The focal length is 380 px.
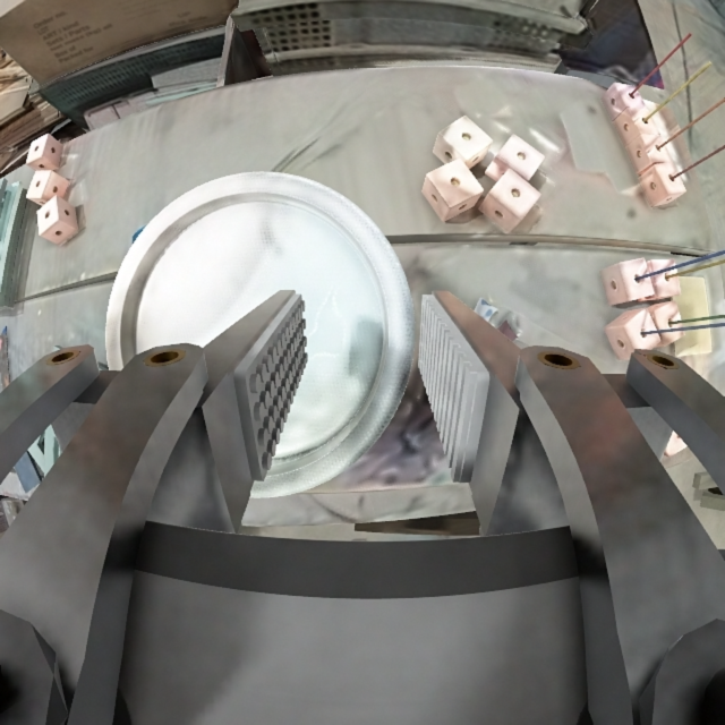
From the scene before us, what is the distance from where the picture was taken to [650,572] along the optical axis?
1.5 centimetres

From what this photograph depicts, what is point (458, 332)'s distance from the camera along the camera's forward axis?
0.072 m

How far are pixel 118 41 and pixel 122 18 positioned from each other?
0.240ft

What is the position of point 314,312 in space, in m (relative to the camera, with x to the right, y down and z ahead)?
(-0.019, -0.020, 0.145)

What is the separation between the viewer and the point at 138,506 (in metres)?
0.024

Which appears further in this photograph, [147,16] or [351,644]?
[147,16]

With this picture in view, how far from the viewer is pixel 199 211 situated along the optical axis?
13.9 centimetres

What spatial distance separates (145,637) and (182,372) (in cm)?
3.1

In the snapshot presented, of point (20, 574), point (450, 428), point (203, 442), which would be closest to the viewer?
point (20, 574)

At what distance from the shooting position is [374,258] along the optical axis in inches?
5.34

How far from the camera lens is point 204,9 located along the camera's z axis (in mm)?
502

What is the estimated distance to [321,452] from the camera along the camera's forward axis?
0.471ft

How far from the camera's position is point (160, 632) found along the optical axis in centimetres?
1.7

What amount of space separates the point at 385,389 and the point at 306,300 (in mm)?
46

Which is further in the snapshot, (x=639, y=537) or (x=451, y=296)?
(x=451, y=296)

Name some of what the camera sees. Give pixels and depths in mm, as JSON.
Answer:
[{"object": "pink block", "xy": [454, 178], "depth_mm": 231}]

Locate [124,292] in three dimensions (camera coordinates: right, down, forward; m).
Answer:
(-0.102, -0.030, 0.137)

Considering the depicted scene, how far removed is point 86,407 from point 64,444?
1.1 cm
